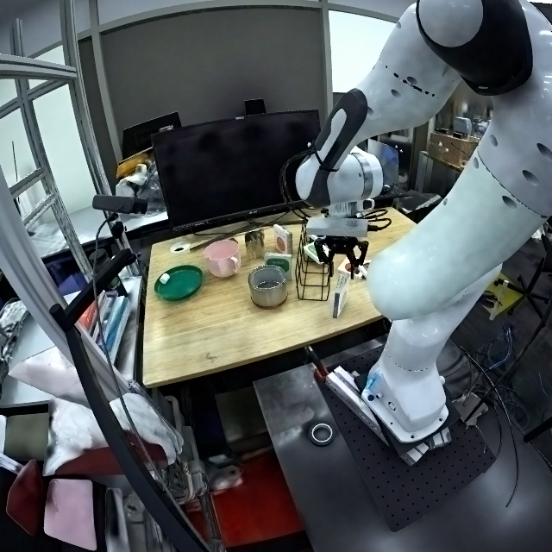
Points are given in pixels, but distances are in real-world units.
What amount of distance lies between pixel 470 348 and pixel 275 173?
5.204ft

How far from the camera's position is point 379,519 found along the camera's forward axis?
0.376 m

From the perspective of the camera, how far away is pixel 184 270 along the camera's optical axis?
1.007m

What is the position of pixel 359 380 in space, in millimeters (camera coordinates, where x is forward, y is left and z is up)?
(584, -193, -243)

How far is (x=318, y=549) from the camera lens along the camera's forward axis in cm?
34.4

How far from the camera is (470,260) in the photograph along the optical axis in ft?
0.817

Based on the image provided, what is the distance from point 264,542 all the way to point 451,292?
123.2 centimetres

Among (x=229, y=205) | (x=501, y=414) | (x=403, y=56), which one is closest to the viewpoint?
(x=403, y=56)

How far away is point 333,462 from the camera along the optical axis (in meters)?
0.500

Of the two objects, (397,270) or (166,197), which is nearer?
(397,270)

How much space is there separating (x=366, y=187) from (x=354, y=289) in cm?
45.0

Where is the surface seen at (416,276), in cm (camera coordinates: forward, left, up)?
(29.4, -16.5, -0.1)

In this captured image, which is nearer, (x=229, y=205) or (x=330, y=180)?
(x=330, y=180)

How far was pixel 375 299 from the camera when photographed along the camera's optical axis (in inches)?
13.40

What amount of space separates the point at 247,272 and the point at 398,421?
693 mm

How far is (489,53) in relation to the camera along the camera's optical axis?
10.6cm

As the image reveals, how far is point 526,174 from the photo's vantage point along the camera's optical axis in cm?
15.6
